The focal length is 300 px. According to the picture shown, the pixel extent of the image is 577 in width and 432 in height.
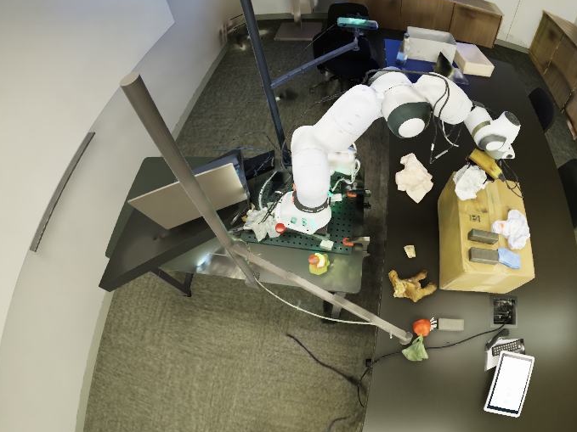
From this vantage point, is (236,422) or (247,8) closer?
(247,8)

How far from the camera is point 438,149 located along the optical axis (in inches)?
61.09

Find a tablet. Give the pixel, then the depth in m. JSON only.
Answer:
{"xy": [517, 369], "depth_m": 0.889}

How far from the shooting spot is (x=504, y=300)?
43.84 inches

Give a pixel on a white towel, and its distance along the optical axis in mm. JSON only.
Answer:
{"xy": [462, 182], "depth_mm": 1072}

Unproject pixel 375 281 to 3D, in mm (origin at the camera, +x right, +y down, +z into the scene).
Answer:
(596, 449, 1973)

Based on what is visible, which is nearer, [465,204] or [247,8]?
[247,8]

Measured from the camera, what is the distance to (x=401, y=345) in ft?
3.63

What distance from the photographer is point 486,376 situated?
38.25 inches

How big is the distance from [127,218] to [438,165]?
1678mm

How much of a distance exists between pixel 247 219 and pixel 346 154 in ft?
1.55

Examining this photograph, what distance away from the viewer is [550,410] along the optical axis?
80.5cm

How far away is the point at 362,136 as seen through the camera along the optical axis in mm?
2594

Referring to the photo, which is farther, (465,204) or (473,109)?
(465,204)

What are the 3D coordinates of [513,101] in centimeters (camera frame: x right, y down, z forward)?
(169.2, -88.2, 170.5)

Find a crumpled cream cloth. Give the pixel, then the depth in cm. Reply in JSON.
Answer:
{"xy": [415, 176], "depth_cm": 141.4}

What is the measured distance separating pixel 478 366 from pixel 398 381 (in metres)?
0.37

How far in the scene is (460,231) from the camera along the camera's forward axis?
1.04 metres

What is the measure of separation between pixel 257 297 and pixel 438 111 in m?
1.69

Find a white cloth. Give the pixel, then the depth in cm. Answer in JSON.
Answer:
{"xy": [518, 227], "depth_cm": 94.5}

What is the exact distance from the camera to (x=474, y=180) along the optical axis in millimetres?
1070

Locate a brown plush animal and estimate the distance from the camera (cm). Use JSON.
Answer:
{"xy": [413, 288], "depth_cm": 115.7}
